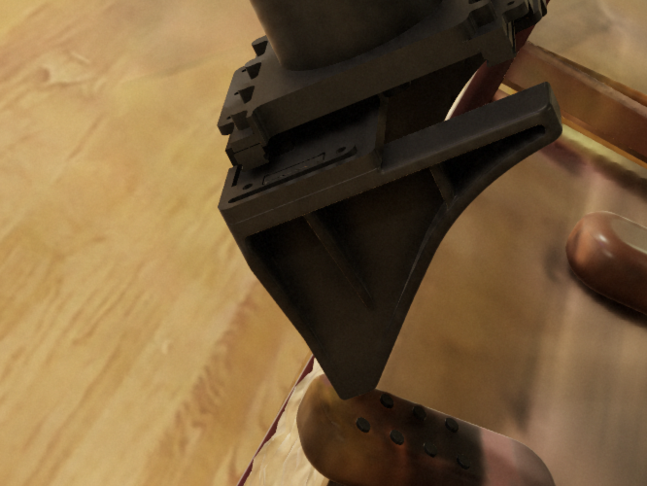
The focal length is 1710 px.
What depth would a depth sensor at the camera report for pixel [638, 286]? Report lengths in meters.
0.806 m
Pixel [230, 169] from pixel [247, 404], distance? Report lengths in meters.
0.955 m
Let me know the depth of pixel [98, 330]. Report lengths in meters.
1.444 m
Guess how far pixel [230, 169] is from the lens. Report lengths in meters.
0.519 m
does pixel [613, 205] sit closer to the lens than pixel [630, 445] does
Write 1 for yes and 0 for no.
0
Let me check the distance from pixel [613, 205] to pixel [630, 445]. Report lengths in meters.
0.248 m
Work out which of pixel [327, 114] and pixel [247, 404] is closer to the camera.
Pixel [327, 114]
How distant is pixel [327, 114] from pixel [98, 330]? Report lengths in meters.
0.953 m
